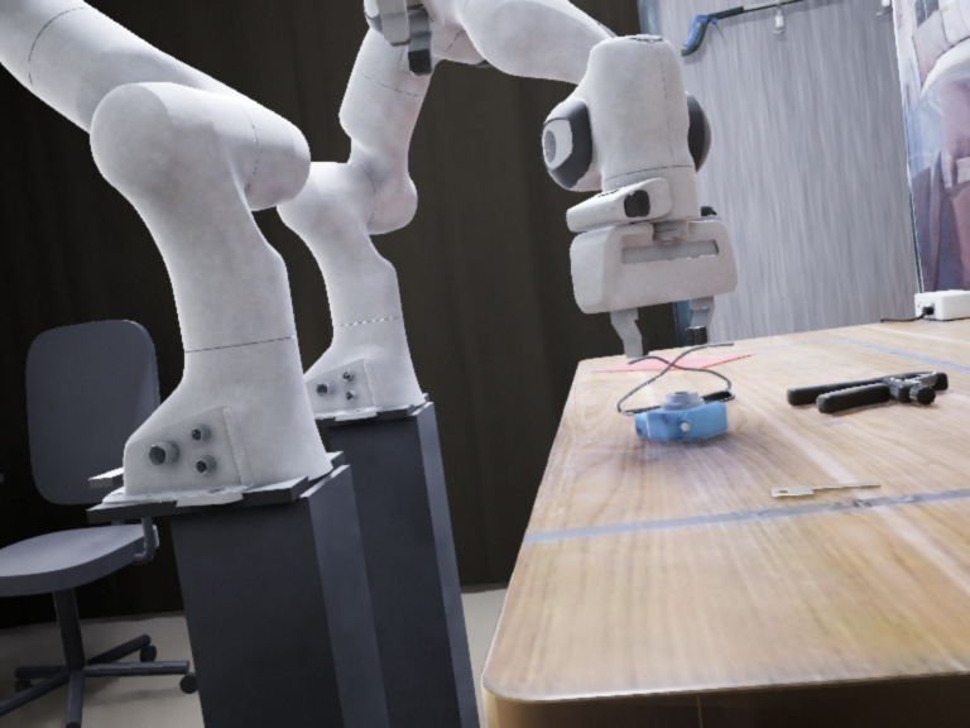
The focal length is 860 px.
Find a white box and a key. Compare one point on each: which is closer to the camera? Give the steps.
White box: pixel (931, 306), depth ≈ 159.4 cm
Key: pixel (783, 492), depth ≈ 58.1 cm
Compare the depths: 58.1 < 159.4
Answer: key
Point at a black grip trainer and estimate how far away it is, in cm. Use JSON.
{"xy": [939, 382], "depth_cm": 86.9}
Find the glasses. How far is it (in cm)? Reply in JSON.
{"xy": [721, 397], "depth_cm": 100.2}
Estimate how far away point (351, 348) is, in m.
1.316
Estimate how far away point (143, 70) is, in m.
0.855
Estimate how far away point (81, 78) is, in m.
0.835
